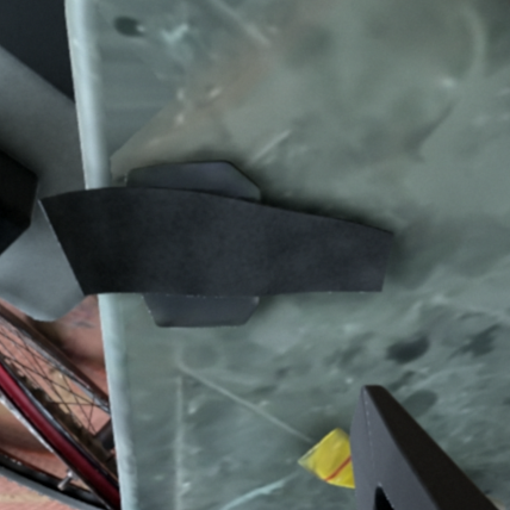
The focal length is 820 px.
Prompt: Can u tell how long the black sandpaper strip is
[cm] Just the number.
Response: 10.3

